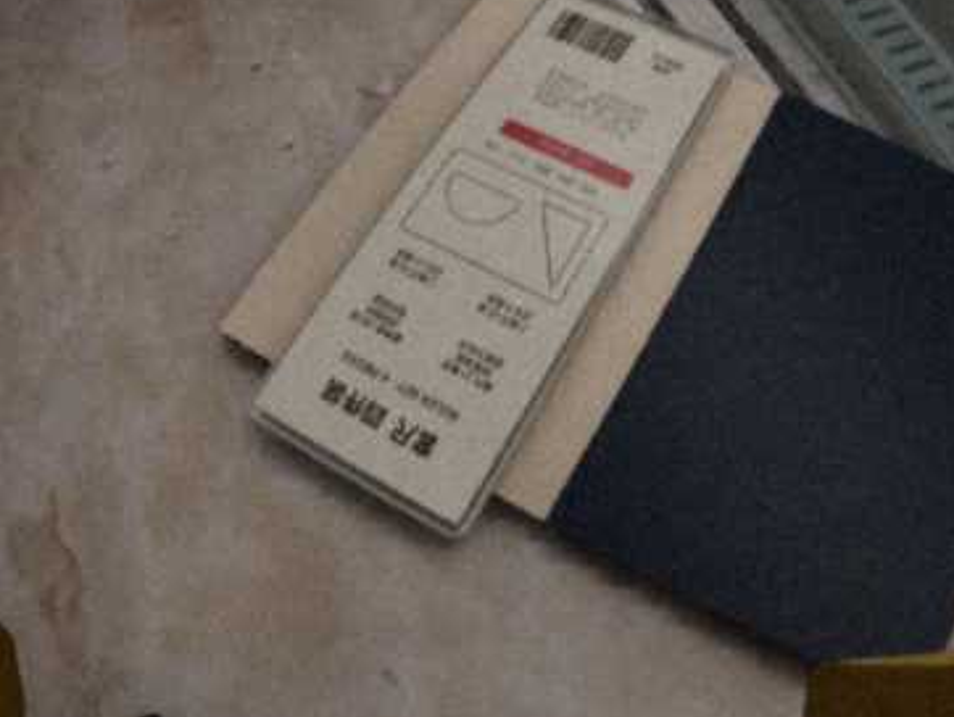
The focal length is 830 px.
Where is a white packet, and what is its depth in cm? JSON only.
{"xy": [422, 423], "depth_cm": 23.9}
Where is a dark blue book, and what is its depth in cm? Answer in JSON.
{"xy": [860, 286], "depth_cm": 26.0}
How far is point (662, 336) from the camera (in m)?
0.26
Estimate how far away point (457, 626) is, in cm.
23.3
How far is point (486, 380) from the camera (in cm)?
24.4
